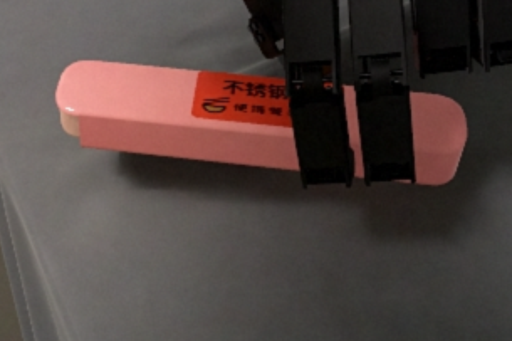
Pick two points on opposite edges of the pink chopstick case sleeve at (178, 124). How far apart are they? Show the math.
Real size ~ 4.5 cm
Edges: (175, 157), (184, 69)
Size in the image = sqrt((184 - 175)**2 + (157 - 69)**2) = 88 px
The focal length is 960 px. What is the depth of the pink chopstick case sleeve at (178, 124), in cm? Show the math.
Depth = focal length * real size / size in the image = 960 * 4.5 / 88 = 49.1 cm
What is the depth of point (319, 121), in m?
0.388
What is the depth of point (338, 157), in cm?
39.9
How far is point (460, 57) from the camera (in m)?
0.401
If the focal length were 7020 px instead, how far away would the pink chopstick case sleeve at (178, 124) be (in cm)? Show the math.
Depth = focal length * real size / size in the image = 7020 * 4.5 / 88 = 359.0 cm
